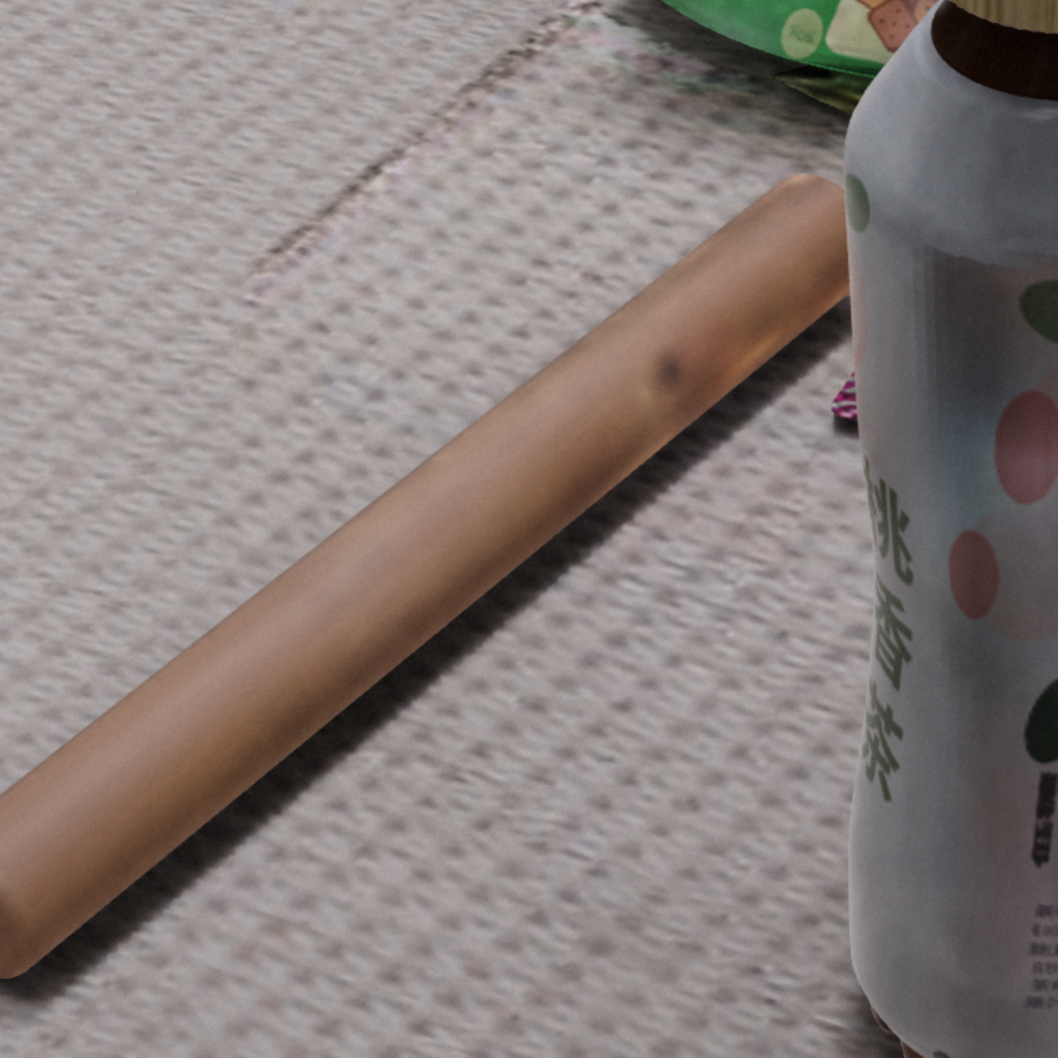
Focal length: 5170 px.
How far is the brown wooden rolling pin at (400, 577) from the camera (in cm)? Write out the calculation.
True size ≈ 2.4 cm
Edge pixels: (352, 516), (442, 629)
Size in pixels = √((442 - 352)² + (629 - 516)²) = 144 px
Distance from the camera = focal length × true size / size in pixels = 5170 × 2.4 / 144 = 86.2 cm
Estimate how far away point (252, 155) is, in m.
1.022
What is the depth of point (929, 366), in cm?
70.4
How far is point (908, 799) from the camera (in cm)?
75.2
